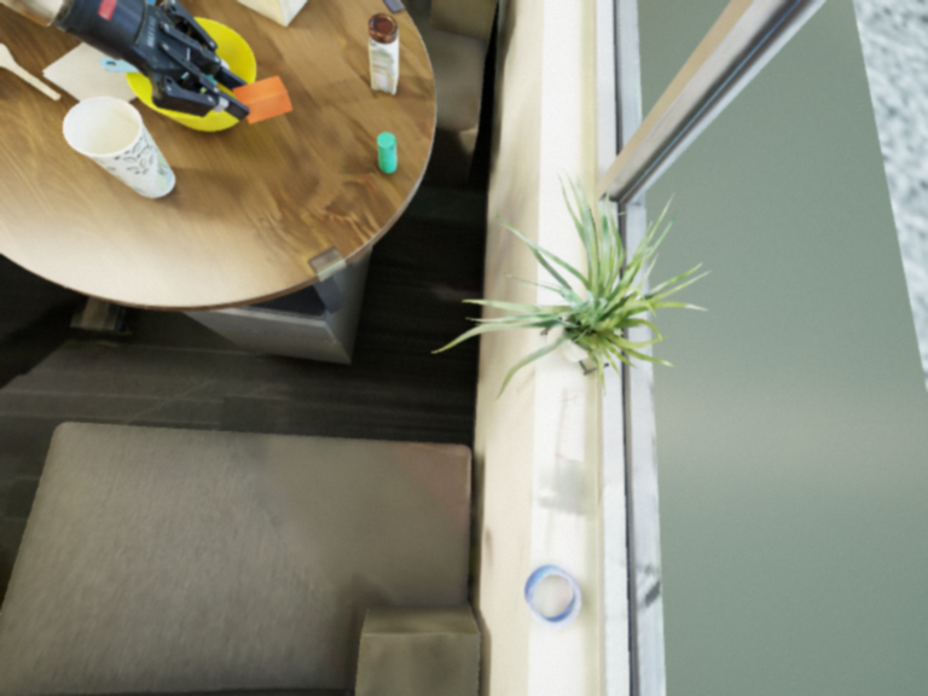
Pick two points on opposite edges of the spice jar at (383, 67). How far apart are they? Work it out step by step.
True size ≈ 8.3 cm
Edges: (383, 45), (383, 93)
Size in the image = 93 − 45 = 48 px
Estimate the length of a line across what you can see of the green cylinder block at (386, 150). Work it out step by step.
True size ≈ 6.3 cm
Edges: (386, 132), (386, 172)
Size in the image = 172 − 132 = 40 px
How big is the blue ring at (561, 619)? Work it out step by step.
True size ≈ 10.5 cm
Edges: (524, 596), (581, 596)
Size in the image = 581 − 524 = 57 px
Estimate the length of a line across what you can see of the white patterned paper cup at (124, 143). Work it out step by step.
True size ≈ 8.3 cm
Edges: (106, 170), (141, 119)
Size in the image = √((141 − 106)² + (170 − 119)²) = 62 px
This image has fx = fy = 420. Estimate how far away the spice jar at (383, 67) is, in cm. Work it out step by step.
Depth = focal length × true size / size in the image = 420 × 8.3 / 48 = 72.6 cm
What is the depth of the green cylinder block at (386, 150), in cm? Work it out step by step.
Depth = focal length × true size / size in the image = 420 × 6.3 / 40 = 66.2 cm
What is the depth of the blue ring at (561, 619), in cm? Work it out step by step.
Depth = focal length × true size / size in the image = 420 × 10.5 / 57 = 77.4 cm
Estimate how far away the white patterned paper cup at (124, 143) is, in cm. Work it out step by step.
Depth = focal length × true size / size in the image = 420 × 8.3 / 62 = 56.2 cm
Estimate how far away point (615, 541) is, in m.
0.79
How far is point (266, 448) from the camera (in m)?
1.20
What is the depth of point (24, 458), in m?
1.42
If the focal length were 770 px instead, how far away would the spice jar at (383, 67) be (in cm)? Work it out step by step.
Depth = focal length × true size / size in the image = 770 × 8.3 / 48 = 133.1 cm
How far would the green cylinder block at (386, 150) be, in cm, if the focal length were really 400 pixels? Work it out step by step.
Depth = focal length × true size / size in the image = 400 × 6.3 / 40 = 63.0 cm
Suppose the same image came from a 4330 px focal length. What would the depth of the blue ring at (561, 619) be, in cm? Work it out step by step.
Depth = focal length × true size / size in the image = 4330 × 10.5 / 57 = 797.6 cm
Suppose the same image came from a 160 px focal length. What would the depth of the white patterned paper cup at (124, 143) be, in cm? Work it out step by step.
Depth = focal length × true size / size in the image = 160 × 8.3 / 62 = 21.4 cm
